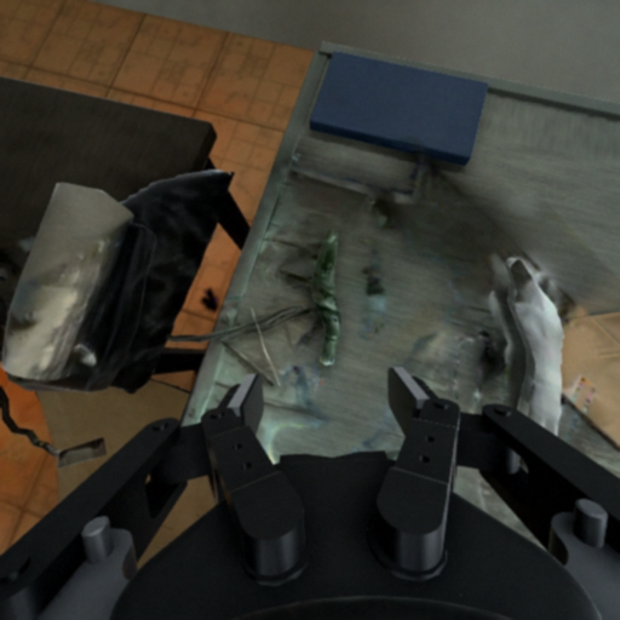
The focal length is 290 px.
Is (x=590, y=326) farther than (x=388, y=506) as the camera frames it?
Yes

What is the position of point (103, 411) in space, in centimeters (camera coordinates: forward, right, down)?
(49.2, -35.1, 17.2)

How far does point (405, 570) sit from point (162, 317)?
350mm

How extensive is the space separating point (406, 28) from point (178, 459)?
142.1 cm

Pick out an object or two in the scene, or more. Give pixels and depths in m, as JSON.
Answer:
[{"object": "dark blue rectangular slab", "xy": [379, 105], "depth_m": 0.322}]

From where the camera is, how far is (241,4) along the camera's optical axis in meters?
1.098

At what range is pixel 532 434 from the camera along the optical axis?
0.087 m

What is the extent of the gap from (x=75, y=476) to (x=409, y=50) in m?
1.594

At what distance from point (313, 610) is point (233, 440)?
0.206ft

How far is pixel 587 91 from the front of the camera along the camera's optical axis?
1.015m

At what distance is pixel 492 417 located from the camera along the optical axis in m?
0.097

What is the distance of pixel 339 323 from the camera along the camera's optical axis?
0.278m

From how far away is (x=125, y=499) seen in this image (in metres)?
0.076

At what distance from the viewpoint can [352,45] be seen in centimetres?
111.4

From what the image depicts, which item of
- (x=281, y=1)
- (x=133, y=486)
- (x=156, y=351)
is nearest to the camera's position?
(x=133, y=486)

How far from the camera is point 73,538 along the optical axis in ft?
0.199

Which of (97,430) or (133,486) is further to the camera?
(97,430)

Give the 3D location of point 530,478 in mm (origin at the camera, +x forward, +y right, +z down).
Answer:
(80, 61, 47)
